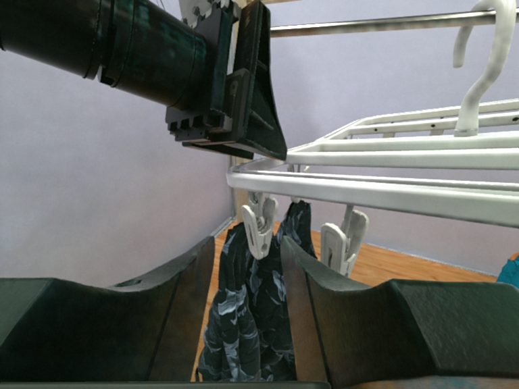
Question: Which side of the fingers is the wooden rack at (432, 18) on, and how far over?
Answer: Right: 0.157 m

Question: Going 0.26 m along the direction the fingers point: short of the wooden rack at (432, 18) still? Reply YES or NO.
Answer: NO

Question: How far the fingers are from pixel (253, 215)?
Answer: 0.027 m

Question: How should I move, left or right, to get my gripper in line with pixel (102, 65)?
Answer: Left

Question: Relative to my fingertips, how far to the side is pixel (240, 172)?
Answer: Left: 0.008 m

